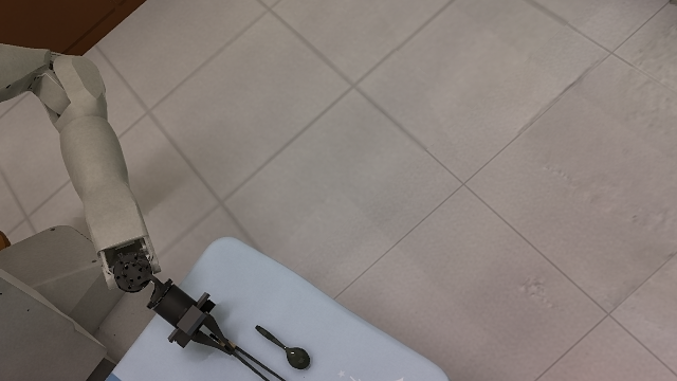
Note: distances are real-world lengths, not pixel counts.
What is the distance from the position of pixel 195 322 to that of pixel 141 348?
0.28 meters

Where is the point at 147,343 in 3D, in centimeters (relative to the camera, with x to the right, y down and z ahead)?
(-35.6, 28.5, 168.8)

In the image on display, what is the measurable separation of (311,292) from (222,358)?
0.20m

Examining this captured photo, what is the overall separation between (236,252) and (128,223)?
0.793 feet

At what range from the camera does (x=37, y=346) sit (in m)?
1.77

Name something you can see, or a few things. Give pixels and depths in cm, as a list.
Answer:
- black spoon (296, 354): 154.1 cm

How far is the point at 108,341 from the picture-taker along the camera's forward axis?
2071 mm

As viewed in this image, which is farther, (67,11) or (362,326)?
(67,11)

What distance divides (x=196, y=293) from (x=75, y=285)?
45.0cm

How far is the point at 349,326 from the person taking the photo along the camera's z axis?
153.1cm

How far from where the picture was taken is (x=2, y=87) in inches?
63.39

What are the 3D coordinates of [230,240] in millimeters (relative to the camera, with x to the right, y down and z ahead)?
(-208, 96, 1734)

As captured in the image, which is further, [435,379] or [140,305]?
[140,305]

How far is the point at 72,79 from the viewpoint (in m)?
1.69

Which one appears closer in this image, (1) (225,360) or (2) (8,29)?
(1) (225,360)

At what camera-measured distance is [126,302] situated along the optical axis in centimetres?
210.6

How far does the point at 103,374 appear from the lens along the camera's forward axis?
1.96m

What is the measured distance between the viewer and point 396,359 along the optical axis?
4.806 ft
